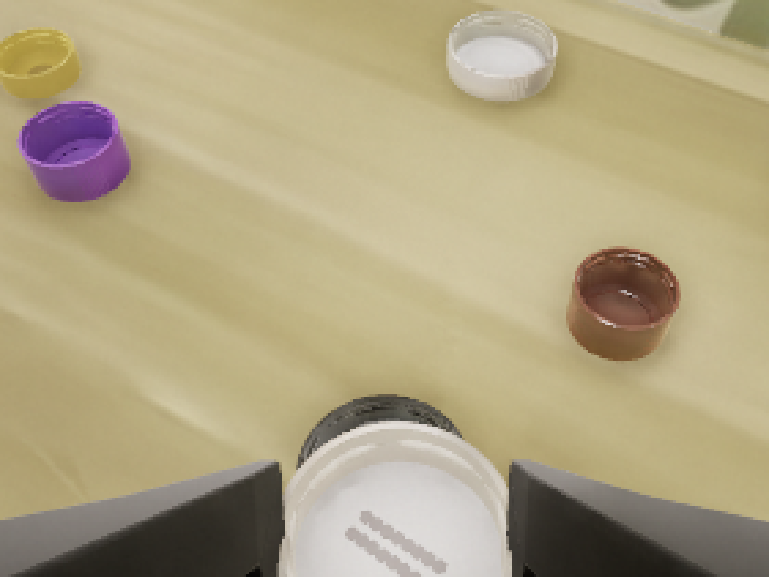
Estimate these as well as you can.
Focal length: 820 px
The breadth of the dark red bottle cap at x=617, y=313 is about 0.028 meters.
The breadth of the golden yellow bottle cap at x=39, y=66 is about 0.029 meters.
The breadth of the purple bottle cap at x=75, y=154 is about 0.030 meters.
